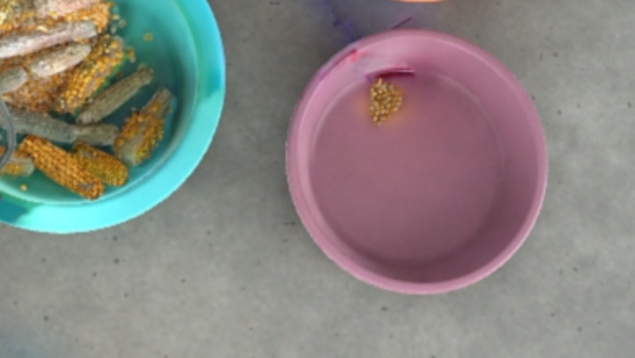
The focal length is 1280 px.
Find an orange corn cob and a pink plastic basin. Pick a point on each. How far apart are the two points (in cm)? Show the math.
Orange corn cob: at (85, 157), depth ~ 173.7 cm
Pink plastic basin: at (475, 146), depth ~ 186.7 cm
Gap across the image ~ 54.7 cm
Depth gap = 186.7 - 173.7 = 13.0 cm
Distance = sqrt(gap across the image**2 + depth gap**2) = sqrt(54.7**2 + 13.0**2) = 56.2 cm
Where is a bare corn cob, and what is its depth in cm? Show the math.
Position in the image: (53, 62)
Opposite edges: (27, 69), (91, 48)
Size in the image = sqrt((91 - 27)**2 + (69 - 48)**2) = 67 px
Physical size ~ 9.1 cm
Depth = focal length * physical size / size in the image = 1280 * 9.1 / 67 = 173.9 cm
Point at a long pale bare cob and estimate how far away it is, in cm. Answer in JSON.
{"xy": [26, 44], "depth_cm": 173.7}
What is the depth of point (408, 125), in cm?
185.5
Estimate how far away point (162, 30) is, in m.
1.81
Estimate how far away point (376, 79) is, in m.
1.85
